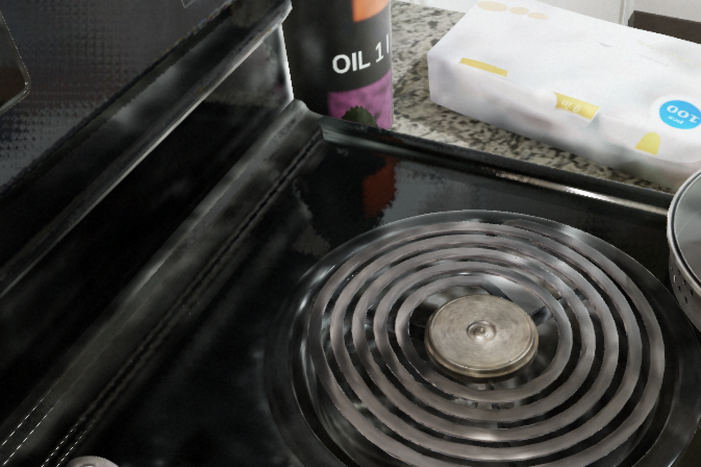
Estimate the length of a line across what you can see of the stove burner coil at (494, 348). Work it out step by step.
Actual size ≈ 18.7 cm
Opposite edges: (309, 348), (664, 348)
Apparent size = 664 - 309 = 355 px
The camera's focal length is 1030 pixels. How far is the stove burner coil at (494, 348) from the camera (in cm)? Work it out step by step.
Distance = focal length · actual size / apparent size = 1030 · 18.7 / 355 = 54.3 cm
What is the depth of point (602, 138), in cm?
76.5
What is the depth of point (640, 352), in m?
0.541
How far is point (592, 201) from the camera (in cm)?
66.4
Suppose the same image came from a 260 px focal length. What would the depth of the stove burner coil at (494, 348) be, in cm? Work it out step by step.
Distance = focal length · actual size / apparent size = 260 · 18.7 / 355 = 13.7 cm
